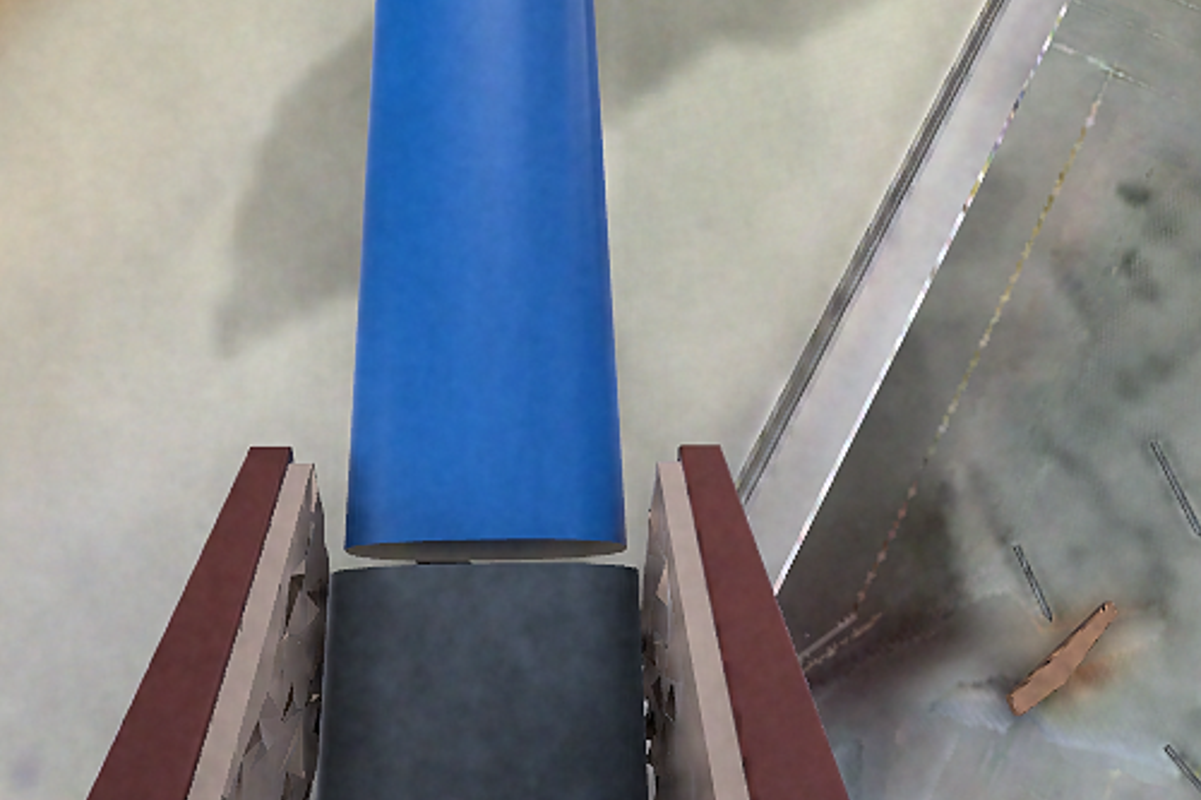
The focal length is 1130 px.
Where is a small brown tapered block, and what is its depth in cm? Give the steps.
Position in the image: (1026, 695)
Opposite edges: (1011, 713), (1116, 607)
Size in pixels = sqrt((1116 - 1011)**2 + (713 - 607)**2) = 149 px
Real size ~ 6.9 cm
Distance from the camera = focal length * real size / size in pixels = 1130 * 6.9 / 149 = 52.3 cm
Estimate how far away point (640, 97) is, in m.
0.148
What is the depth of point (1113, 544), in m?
0.527
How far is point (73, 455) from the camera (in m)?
0.139
